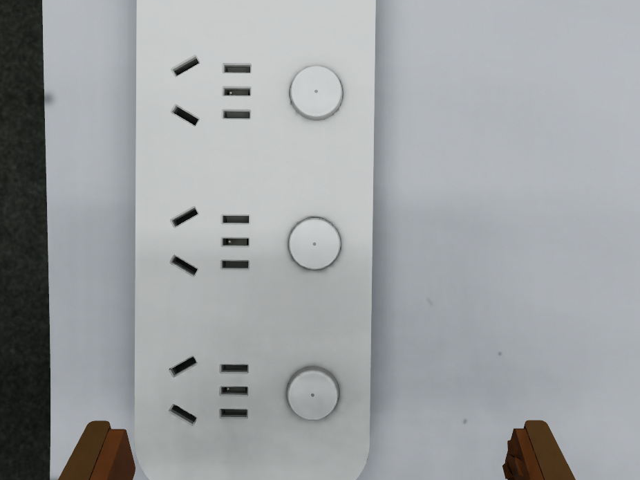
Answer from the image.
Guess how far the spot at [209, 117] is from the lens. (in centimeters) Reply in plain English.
Measured from the camera, the spot at [209, 117] is 16.7 cm away.
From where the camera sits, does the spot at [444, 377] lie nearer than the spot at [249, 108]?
No
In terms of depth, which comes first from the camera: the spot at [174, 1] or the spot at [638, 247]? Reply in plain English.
Weighing the spot at [174, 1] against the spot at [638, 247] for camera distance, the nearer is the spot at [174, 1].
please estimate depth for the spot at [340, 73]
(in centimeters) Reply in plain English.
Relative to the camera, the spot at [340, 73] sits at a depth of 16.7 cm.
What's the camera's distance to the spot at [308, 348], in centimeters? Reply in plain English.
The spot at [308, 348] is at a depth of 16.9 cm.
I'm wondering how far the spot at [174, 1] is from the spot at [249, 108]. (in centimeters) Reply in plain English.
The vector from the spot at [249, 108] to the spot at [174, 1] has a length of 3.6 cm.
